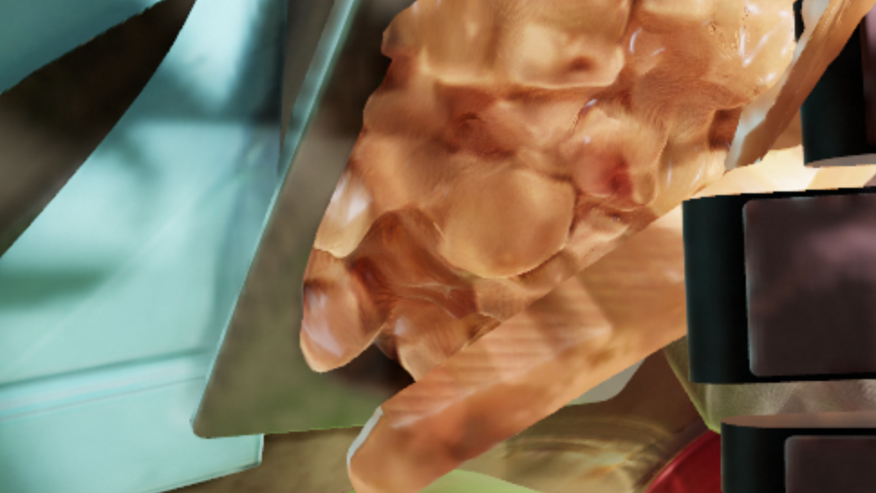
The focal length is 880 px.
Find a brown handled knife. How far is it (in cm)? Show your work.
Pixel: (89, 83)
Edges: (20, 79), (98, 146)
Apparent size = sqrt((98 - 20)^2 + (146 - 79)^2) = 103 px
Real size: about 2.4 cm
Distance = focal length * real size / apparent size = 880 * 2.4 / 103 = 20.5 cm
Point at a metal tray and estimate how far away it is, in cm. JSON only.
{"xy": [268, 378], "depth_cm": 25.7}
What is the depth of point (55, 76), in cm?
20.8
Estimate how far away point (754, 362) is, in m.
0.117
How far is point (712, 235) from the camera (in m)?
0.120
